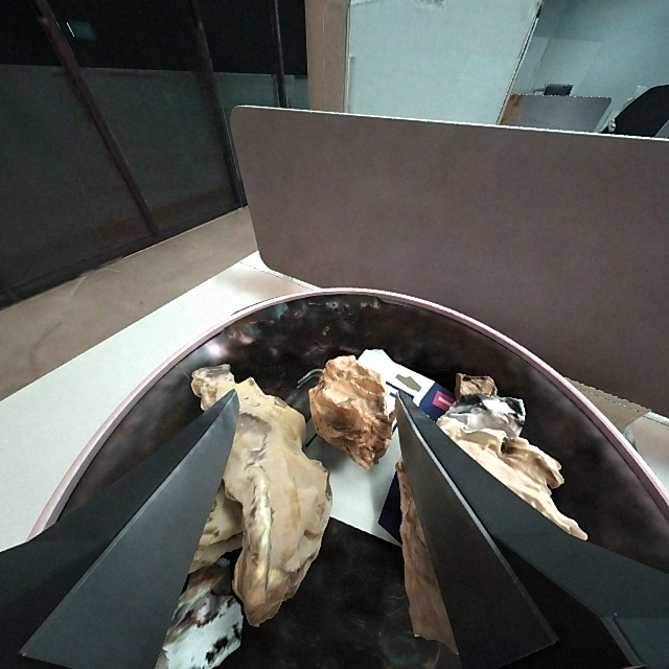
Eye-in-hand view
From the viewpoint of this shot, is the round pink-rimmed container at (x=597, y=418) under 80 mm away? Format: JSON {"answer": false}
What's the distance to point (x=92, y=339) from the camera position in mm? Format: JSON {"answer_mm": 1470}
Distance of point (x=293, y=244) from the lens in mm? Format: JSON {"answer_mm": 550}
